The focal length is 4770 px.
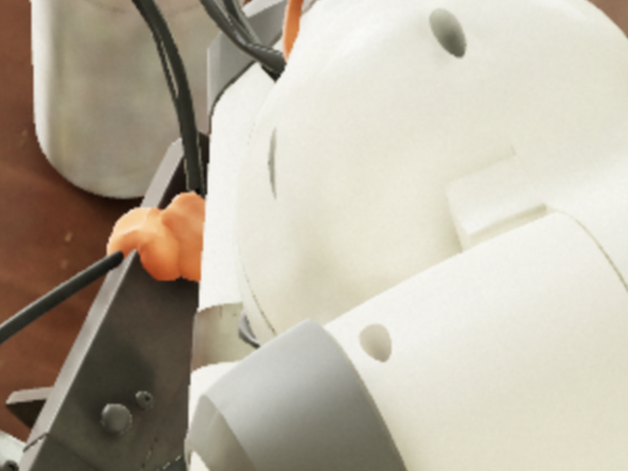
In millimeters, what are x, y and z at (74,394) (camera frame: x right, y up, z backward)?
(-79, -52, -1570)

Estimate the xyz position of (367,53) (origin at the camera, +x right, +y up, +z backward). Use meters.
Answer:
(0.013, 0.044, -1.163)

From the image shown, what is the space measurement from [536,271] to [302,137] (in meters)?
0.101

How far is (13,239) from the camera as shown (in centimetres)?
190.6

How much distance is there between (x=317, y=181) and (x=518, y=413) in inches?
4.64

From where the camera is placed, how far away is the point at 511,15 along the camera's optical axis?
3.814 feet

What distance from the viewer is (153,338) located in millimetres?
1590

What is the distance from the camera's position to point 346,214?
3.803ft

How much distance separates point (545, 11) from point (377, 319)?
0.357 feet

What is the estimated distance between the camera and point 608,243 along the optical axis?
3.592 ft

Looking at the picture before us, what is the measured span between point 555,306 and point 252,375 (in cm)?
7.2

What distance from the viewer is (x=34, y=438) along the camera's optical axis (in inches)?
61.94

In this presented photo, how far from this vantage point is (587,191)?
113.3 centimetres

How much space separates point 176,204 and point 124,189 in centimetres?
31.3

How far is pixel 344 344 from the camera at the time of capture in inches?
43.08

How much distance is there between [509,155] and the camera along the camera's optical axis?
3.769 feet

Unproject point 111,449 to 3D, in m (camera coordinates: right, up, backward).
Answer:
(-0.067, -0.070, -1.572)
